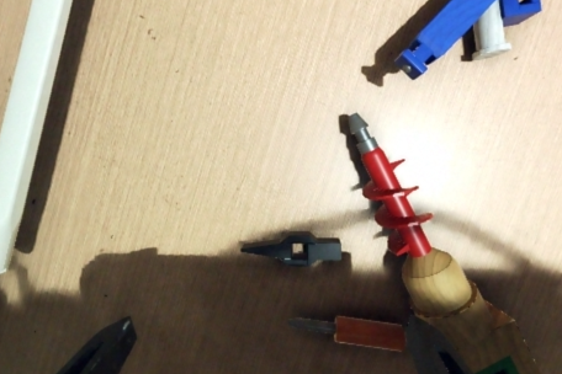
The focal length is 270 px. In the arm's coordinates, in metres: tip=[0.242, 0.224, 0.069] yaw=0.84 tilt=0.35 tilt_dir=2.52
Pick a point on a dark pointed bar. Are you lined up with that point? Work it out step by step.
Dark pointed bar: pixel (316, 247)
Where the gripper would land: (284, 263)
Offset right in the picture ≈ 0.016 m
Offset up in the picture ≈ 0.012 m
Picture right, in the arm's axes = (cos(yaw), sin(yaw)) = (cos(0.84), sin(0.84)) = (0.667, 0.745)
Picture up, in the arm's axes = (-sin(yaw), cos(yaw)) = (-0.745, 0.667)
Move = offset right · picture right + offset up · picture up = 0.016 · (0.667, 0.745) + 0.012 · (-0.745, 0.667) = (0.002, 0.020) m
Goal = tip + move = (0.242, 0.224) + (0.002, 0.020) = (0.244, 0.244) m
Distance to move = √(0.002² + 0.020²) = 0.02010 m
Lined up (within 0.02 m)? 0.02010 ≥ 0.02, so no
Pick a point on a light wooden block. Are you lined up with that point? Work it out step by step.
Light wooden block: pixel (489, 353)
Where the gripper would land: (284, 263)
Offset right in the picture ≈ 0.087 m
Offset up in the picture ≈ -0.024 m
Picture right, in the arm's axes = (cos(yaw), sin(yaw)) = (cos(0.84), sin(0.84)) = (0.667, 0.745)
Picture up, in the arm's axes = (-sin(yaw), cos(yaw)) = (-0.745, 0.667)
Move = offset right · picture right + offset up · picture up = 0.087 · (0.667, 0.745) + (-0.024) · (-0.745, 0.667) = (0.076, 0.049) m
Goal = tip + move = (0.242, 0.224) + (0.076, 0.049) = (0.318, 0.273) m
Distance to move = √(0.076² + 0.049²) = 0.090 m
Lined up (within 0.02 m)? 0.090 ≥ 0.02, so no
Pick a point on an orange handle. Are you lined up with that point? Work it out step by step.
Orange handle: pixel (349, 326)
Where the gripper would land: (284, 263)
Offset right in the picture ≈ 0.033 m
Offset up in the picture ≈ -0.027 m
Picture right, in the arm's axes = (cos(yaw), sin(yaw)) = (cos(0.84), sin(0.84)) = (0.667, 0.745)
Picture up, in the arm's axes = (-sin(yaw), cos(yaw)) = (-0.745, 0.667)
Move = offset right · picture right + offset up · picture up = 0.033 · (0.667, 0.745) + (-0.027) · (-0.745, 0.667) = (0.042, 0.007) m
Goal = tip + move = (0.242, 0.224) + (0.042, 0.007) = (0.284, 0.231) m
Distance to move = √(0.042² + 0.007²) = 0.043 m
Lined up (within 0.02 m)? 0.043 ≥ 0.02, so no
